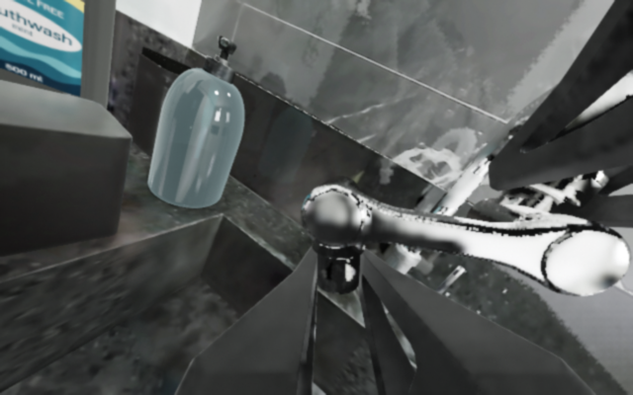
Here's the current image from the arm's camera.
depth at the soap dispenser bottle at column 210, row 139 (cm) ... 19.9
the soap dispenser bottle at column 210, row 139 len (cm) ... 13.7
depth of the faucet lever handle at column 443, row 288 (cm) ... 22.0
